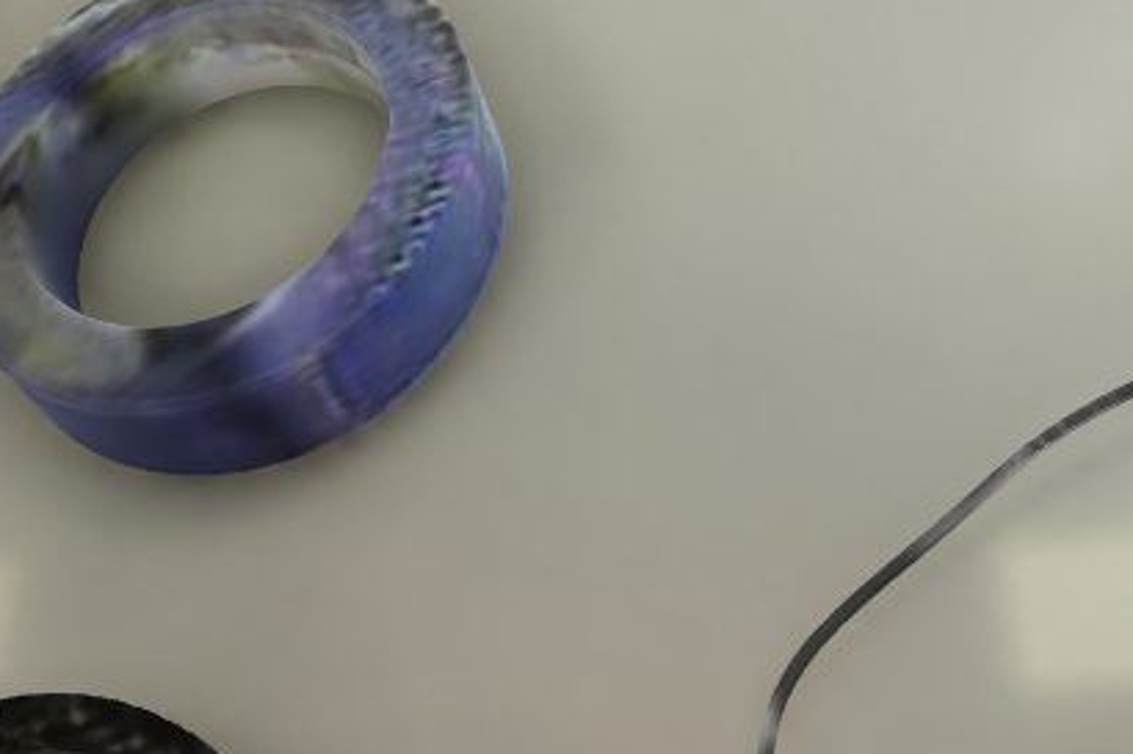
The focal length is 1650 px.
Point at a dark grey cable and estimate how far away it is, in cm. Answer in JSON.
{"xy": [813, 644], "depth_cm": 24.4}
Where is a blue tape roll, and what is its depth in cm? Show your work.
Position in the image: (227, 23)
Endpoints: (36, 404), (436, 4)
Apparent size = √((436 − 36)² + (404 − 4)²) = 566 px
Actual size ≈ 10.5 cm
Depth = focal length × actual size ÷ apparent size = 1650 × 10.5 ÷ 566 = 30.6 cm
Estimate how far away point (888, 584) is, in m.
0.246
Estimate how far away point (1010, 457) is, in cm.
24.7
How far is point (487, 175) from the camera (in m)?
0.300
